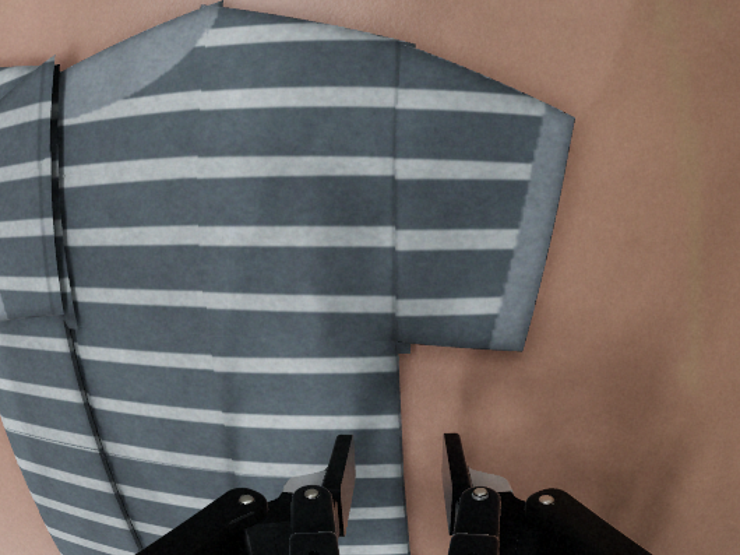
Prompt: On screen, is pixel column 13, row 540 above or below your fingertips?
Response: below

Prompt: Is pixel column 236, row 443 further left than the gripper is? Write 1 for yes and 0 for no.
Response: 1

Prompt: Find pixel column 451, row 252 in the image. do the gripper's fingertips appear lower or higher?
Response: lower

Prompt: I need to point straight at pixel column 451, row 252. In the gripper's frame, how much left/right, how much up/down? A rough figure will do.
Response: 1in to the right, 3in up

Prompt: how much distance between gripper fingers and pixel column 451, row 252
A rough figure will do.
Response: about 3in

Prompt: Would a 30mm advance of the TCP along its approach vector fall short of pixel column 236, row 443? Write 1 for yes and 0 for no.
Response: 0

